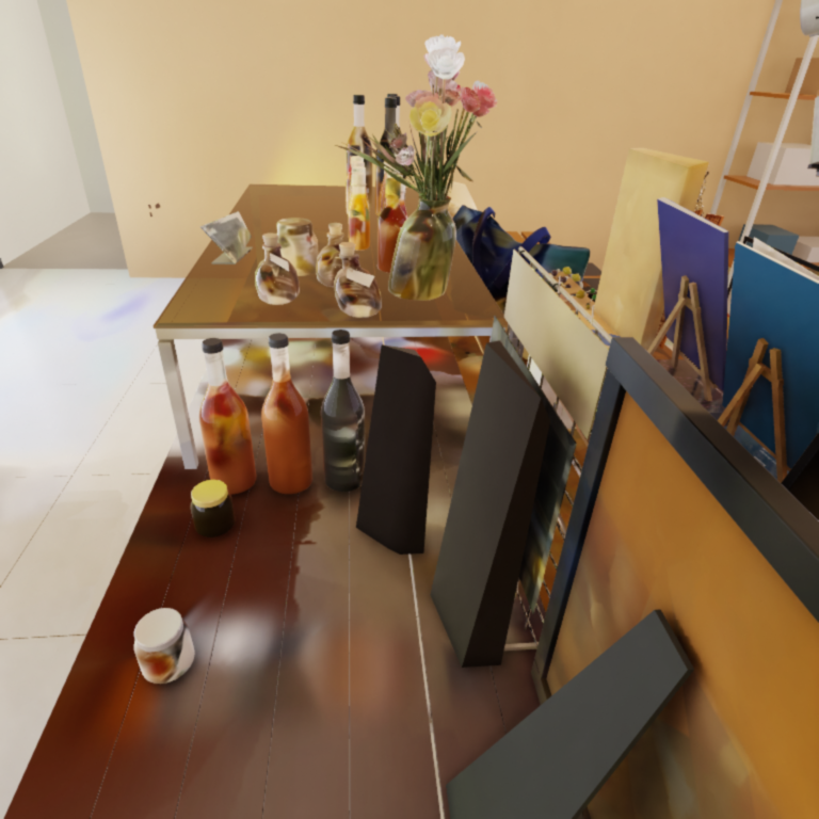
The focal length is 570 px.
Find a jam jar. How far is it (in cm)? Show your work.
Pixel: (151, 651)
Edge pixels: (152, 611), (174, 679)
Size in pixels = sqrt((174 - 152)**2 + (679 - 611)**2) = 71 px
Physical size ~ 9.2 cm
Distance = focal length * physical size / size in pixels = 570 * 9.2 / 71 = 73.9 cm
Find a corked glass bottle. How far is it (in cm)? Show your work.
Pixel: (355, 292)
Edge pixels: (340, 243), (365, 317)
Size in pixels = sqrt((365 - 340)**2 + (317 - 243)**2) = 78 px
Physical size ~ 13.9 cm
Distance = focal length * physical size / size in pixels = 570 * 13.9 / 78 = 101.6 cm
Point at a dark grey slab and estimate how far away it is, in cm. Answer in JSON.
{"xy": [478, 608], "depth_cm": 70.2}
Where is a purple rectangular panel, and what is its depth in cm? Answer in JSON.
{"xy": [704, 246], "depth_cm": 64.5}
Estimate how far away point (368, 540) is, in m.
0.956
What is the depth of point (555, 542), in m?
0.969
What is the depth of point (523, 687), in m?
0.742
